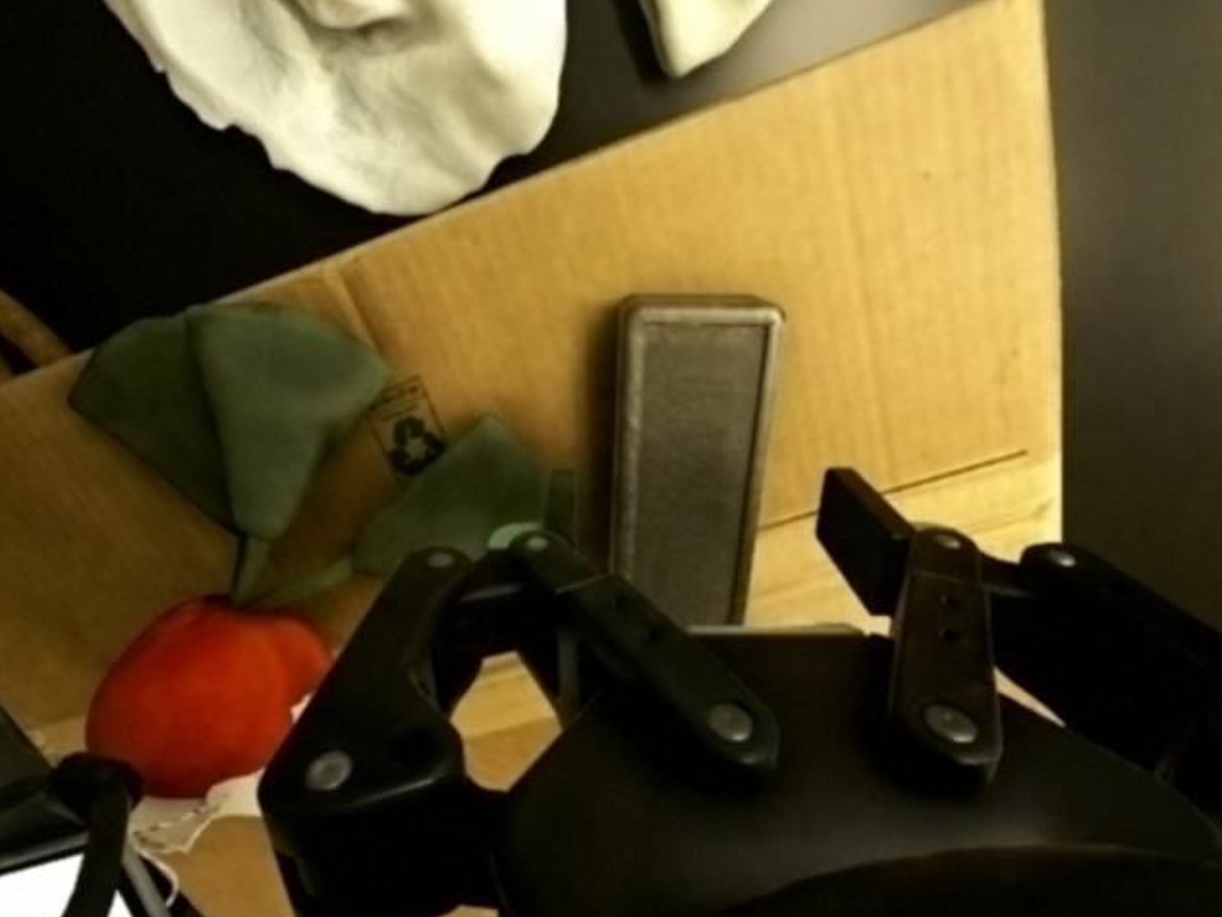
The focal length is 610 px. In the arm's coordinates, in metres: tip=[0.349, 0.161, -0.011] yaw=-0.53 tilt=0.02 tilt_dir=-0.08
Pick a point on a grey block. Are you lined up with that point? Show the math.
Grey block: pixel (678, 456)
Spot straight below the gripper: (677, 451)
Gap right in the picture ≈ 0.000 m
Gap up in the picture ≈ -0.002 m
Picture right, in the arm's axes = (cos(yaw), sin(yaw)) = (cos(-0.53), sin(-0.53)) = (0.863, -0.506)
Picture up, in the arm's axes = (-sin(yaw), cos(yaw)) = (0.506, 0.863)
Move = gap right × picture right + gap up × picture up = 0.000 × (0.863, -0.506) + (-0.002) × (0.506, 0.863) = (-0.001, -0.002) m
Goal = tip + move = (0.349, 0.161) + (-0.001, -0.002) = (0.348, 0.159) m
Distance to move = √((-0.001)² + (-0.002)²) = 0.002 m
Lined up (within 0.02 m)? 0.002 < 0.02, so yes
